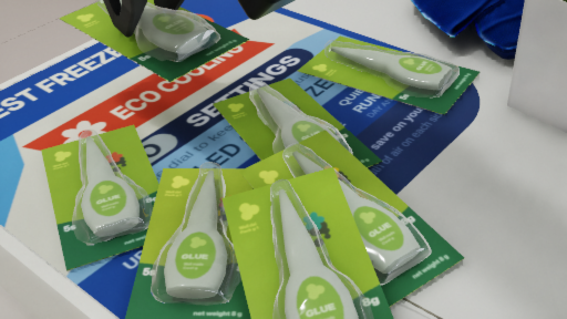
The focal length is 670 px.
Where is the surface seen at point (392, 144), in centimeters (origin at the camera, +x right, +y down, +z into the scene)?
(6.7, -0.9, 41.3)

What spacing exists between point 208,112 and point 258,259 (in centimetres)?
15.9

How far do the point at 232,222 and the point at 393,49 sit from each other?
0.757 feet

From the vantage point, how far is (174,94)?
0.47 meters

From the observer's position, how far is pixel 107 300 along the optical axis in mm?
328

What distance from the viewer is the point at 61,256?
1.162 feet

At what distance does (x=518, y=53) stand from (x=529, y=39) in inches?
0.52

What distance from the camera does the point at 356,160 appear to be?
14.96 inches

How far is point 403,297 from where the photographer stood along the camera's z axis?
1.036 ft

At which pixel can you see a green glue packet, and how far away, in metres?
(178, 35), 0.380 metres

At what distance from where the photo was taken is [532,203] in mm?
364

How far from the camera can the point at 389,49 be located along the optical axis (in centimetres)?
50.2

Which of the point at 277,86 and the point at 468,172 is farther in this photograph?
the point at 277,86

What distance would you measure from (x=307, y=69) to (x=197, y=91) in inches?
3.18

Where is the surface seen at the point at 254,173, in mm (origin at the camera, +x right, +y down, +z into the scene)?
(-16, 8, 373)

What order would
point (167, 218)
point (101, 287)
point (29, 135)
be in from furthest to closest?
point (29, 135)
point (167, 218)
point (101, 287)

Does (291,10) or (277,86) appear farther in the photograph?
(291,10)

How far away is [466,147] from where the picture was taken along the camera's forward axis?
1.331ft
